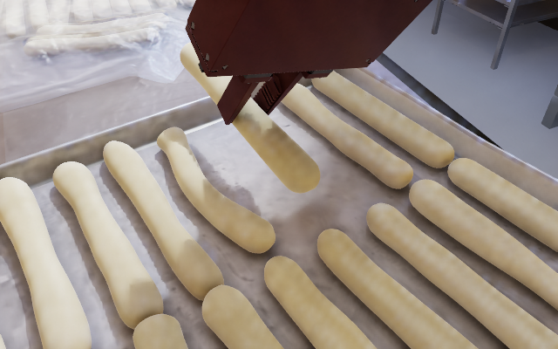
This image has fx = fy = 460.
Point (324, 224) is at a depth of 0.417 metres.
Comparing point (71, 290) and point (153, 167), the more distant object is point (153, 167).
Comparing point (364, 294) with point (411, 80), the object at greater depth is point (411, 80).
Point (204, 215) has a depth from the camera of 0.412 metres.
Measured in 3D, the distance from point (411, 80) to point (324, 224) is 0.305 metres.
